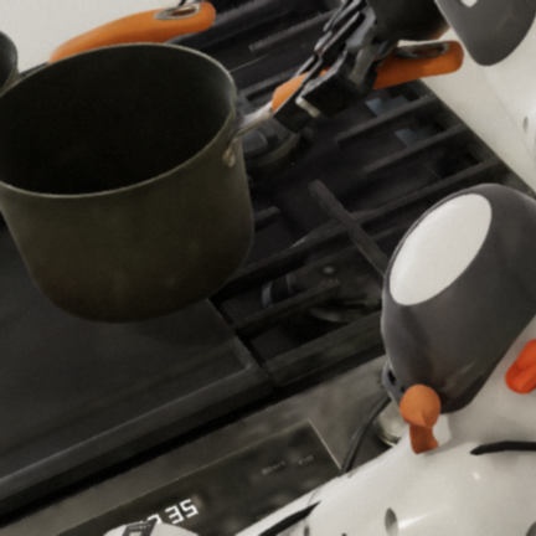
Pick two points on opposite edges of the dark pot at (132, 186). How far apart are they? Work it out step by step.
Real size ~ 21.6 cm
Edges: (104, 322), (162, 43)
Apparent size = sqrt((162 - 104)**2 + (322 - 43)**2) = 285 px
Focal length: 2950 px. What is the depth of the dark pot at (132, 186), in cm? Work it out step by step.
Distance from the camera = focal length * real size / apparent size = 2950 * 21.6 / 285 = 223.6 cm
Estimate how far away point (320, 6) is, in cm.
256.8
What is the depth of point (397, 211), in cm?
225.8
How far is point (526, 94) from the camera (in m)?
1.619
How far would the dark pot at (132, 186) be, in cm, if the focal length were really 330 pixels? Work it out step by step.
Distance from the camera = focal length * real size / apparent size = 330 * 21.6 / 285 = 25.0 cm
